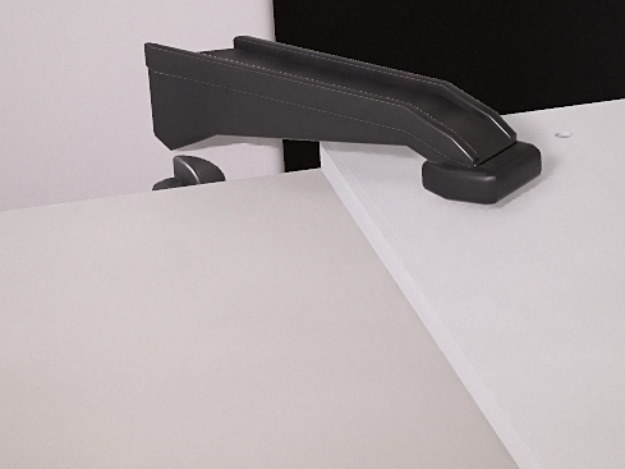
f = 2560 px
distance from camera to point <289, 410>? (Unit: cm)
46.5 centimetres
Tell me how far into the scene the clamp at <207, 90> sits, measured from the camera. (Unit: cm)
56.5 centimetres
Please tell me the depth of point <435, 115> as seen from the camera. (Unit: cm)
53.9 centimetres
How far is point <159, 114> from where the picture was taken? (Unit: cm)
57.6 centimetres
